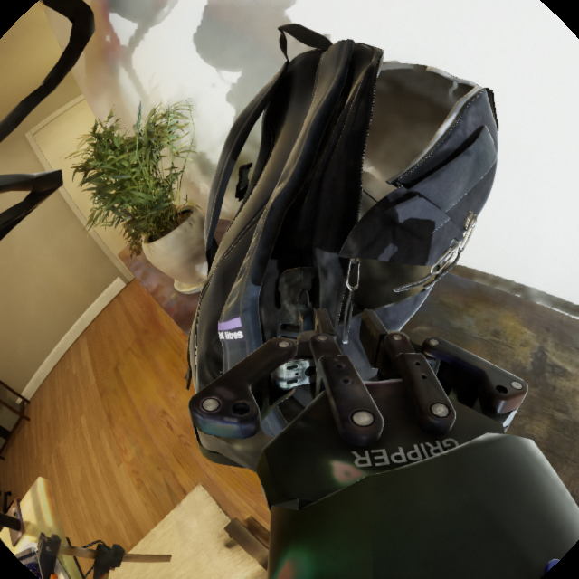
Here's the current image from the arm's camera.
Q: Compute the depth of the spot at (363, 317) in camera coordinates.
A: 16.3 cm
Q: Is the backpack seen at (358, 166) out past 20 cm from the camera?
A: no
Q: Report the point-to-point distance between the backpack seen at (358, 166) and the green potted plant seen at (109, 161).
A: 52.9 cm
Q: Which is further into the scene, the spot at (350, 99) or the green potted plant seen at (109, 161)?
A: the green potted plant seen at (109, 161)
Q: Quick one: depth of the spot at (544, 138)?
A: 16.8 cm
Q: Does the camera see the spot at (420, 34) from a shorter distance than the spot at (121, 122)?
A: yes
